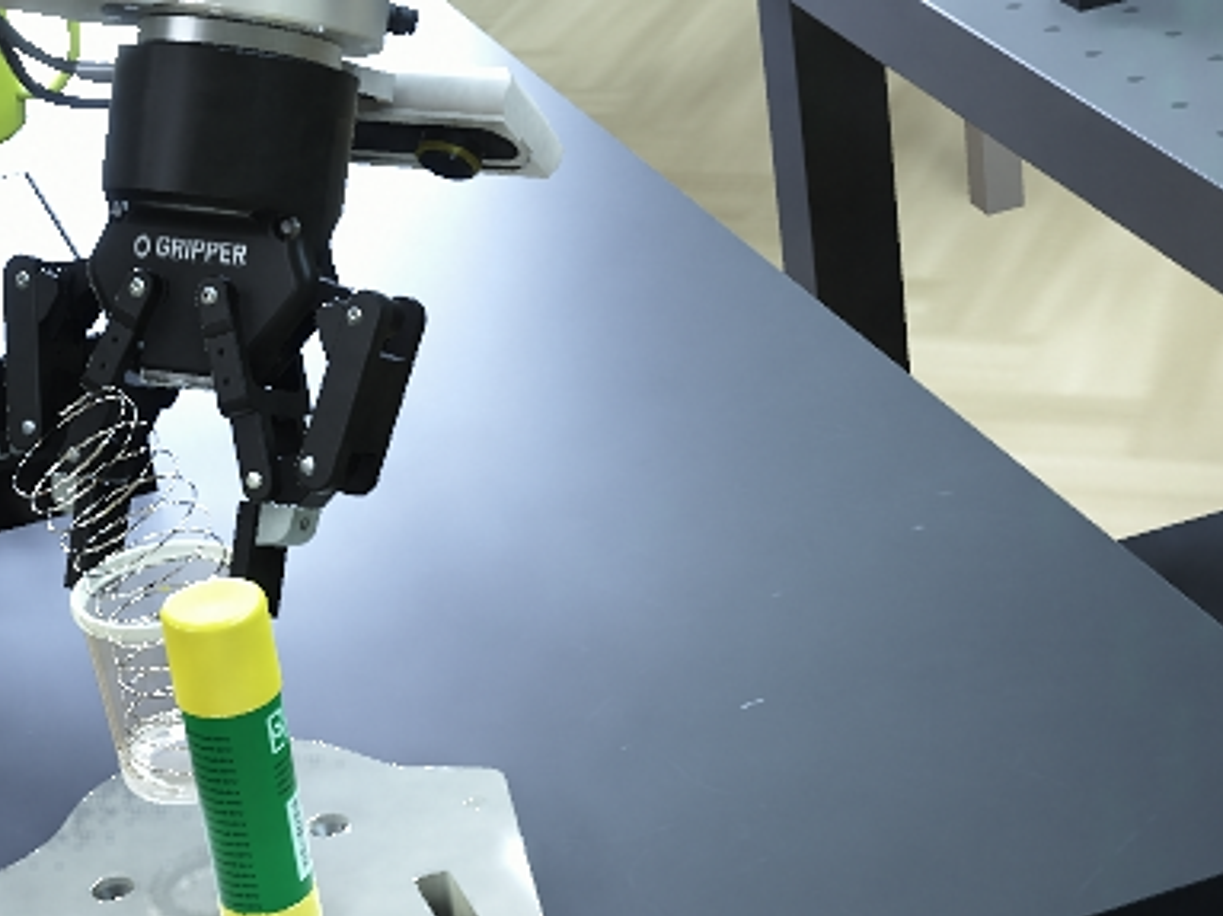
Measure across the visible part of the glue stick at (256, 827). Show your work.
Physical span ≈ 2.8 cm
Endpoints: (207, 837), (302, 819)
Span in the image = sqrt((302 - 207)^2 + (837 - 819)^2) = 97 px
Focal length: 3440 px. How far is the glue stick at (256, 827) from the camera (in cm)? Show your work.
Depth = focal length * physical span / span in the image = 3440 * 2.8 / 97 = 99.3 cm
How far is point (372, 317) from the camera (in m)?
1.009
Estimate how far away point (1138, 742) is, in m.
1.098
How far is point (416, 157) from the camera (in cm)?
110.6
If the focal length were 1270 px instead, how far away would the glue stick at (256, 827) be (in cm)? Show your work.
Depth = focal length * physical span / span in the image = 1270 * 2.8 / 97 = 36.7 cm
